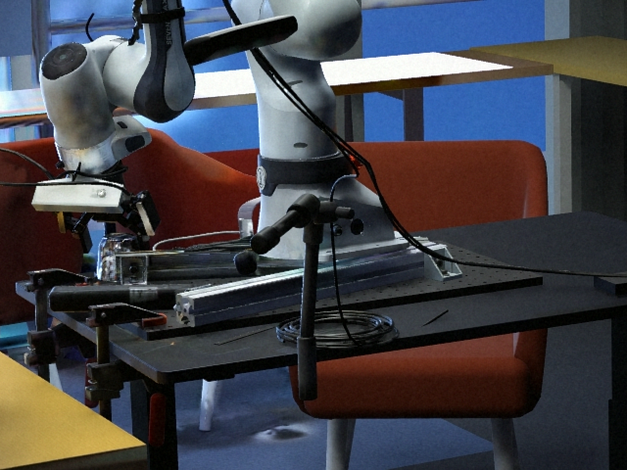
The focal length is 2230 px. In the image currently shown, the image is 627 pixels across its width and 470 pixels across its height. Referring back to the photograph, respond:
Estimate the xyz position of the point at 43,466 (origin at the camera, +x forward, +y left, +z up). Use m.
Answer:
(2.733, 0.331, -0.284)

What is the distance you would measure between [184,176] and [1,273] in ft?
1.581

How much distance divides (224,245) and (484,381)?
1196mm

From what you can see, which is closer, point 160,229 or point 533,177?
point 533,177

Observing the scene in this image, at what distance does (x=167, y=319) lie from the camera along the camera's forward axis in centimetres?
299.4

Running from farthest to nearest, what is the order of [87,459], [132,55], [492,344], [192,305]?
[492,344] > [132,55] > [192,305] > [87,459]

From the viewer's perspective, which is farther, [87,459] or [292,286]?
[292,286]

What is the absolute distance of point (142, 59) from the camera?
3114 millimetres

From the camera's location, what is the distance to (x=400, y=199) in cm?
480.9

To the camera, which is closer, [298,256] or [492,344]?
[298,256]

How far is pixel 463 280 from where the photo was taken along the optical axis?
317.5cm

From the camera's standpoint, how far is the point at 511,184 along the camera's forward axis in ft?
15.712

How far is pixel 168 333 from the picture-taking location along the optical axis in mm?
2943

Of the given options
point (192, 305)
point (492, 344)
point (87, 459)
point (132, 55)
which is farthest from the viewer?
point (492, 344)

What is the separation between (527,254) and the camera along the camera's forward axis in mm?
3397

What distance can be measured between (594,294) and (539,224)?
503 millimetres

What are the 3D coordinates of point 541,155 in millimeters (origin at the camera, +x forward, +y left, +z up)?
(4771, -488, 171)

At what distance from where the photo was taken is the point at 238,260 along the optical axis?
102.80 inches

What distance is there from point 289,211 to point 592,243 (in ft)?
2.877

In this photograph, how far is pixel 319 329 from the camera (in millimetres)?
2968

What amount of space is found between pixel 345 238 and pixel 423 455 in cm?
211.9

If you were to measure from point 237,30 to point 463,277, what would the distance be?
0.795 metres

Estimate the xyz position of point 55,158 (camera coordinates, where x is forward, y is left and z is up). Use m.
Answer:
(5.077, 0.589, 0.175)
